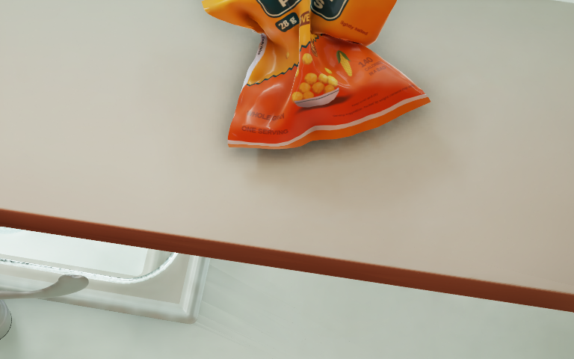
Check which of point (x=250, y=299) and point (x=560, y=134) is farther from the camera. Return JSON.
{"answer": "point (x=250, y=299)"}
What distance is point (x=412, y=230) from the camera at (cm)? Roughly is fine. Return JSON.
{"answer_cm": 79}
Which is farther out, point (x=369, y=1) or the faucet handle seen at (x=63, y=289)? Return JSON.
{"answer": "faucet handle seen at (x=63, y=289)"}
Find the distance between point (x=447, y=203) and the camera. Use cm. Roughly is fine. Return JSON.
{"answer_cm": 80}
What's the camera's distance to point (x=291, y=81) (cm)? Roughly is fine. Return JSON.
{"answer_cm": 79}
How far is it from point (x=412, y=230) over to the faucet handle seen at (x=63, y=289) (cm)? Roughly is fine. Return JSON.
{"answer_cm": 52}
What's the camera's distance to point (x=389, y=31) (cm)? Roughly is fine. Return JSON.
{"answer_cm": 84}
